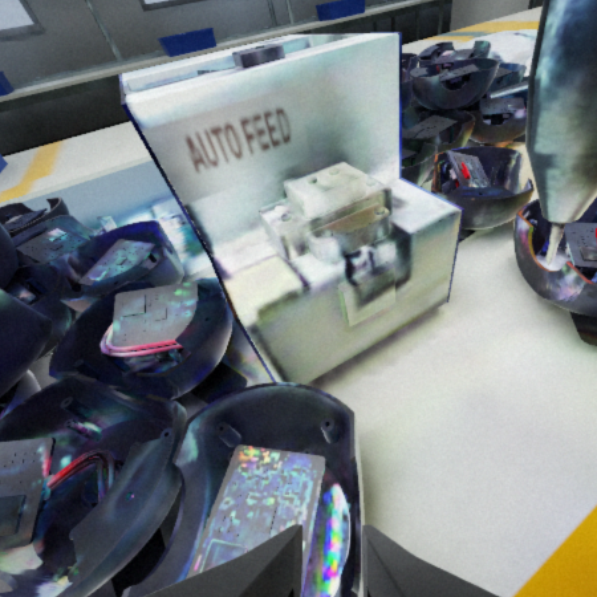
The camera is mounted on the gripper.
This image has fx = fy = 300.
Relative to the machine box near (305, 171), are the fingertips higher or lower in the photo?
Lower

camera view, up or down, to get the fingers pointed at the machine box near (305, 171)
up

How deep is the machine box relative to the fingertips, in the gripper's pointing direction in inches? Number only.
2.1

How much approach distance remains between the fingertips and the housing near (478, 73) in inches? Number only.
8.5

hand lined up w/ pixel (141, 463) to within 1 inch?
No

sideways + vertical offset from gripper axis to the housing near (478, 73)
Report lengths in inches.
6.3 to the right; 14.1 up

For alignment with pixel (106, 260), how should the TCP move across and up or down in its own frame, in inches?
7.7 to the left; 4.8 up

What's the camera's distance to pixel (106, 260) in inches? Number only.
9.9

